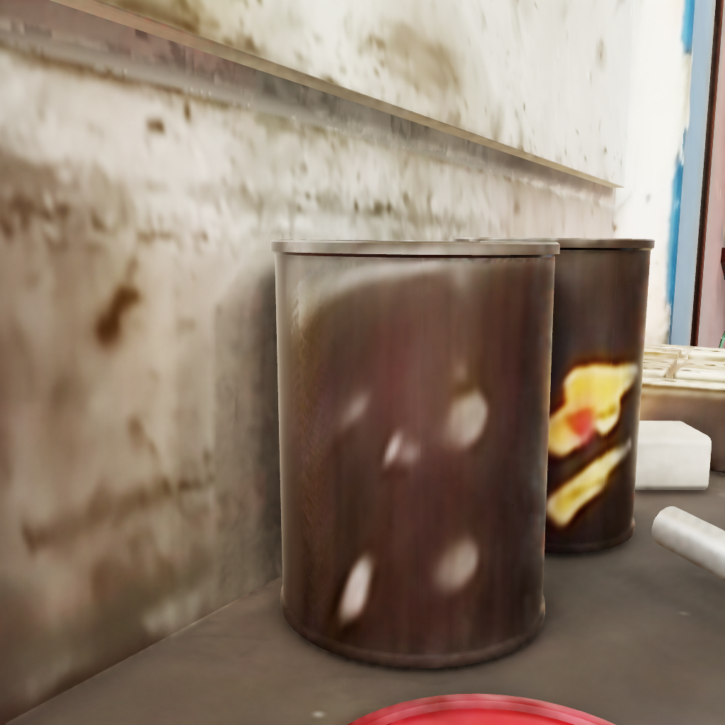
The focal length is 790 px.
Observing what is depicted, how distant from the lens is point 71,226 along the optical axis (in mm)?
236

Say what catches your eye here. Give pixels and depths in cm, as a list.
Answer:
- dark brown can (419, 482): 25.2 cm

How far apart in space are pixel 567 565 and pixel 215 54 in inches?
10.03

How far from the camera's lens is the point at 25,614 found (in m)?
0.235

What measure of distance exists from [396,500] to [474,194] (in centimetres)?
26.6

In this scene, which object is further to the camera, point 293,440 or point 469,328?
point 293,440

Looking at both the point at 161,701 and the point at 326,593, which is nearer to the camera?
the point at 161,701

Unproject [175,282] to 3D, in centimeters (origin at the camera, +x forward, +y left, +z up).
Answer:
(27.4, 6.5, 2.8)

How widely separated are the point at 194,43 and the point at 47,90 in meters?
0.058

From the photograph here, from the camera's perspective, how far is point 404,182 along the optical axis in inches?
15.74

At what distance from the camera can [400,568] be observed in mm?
257

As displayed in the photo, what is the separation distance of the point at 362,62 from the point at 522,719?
0.260m

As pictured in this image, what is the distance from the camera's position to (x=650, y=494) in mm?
447

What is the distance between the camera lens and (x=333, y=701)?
0.244 meters

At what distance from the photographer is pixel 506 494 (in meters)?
0.262

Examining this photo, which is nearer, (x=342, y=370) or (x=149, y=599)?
(x=342, y=370)

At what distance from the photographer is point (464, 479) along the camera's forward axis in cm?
25.4

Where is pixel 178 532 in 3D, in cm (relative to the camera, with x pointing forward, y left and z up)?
(28.6, 6.7, -6.2)
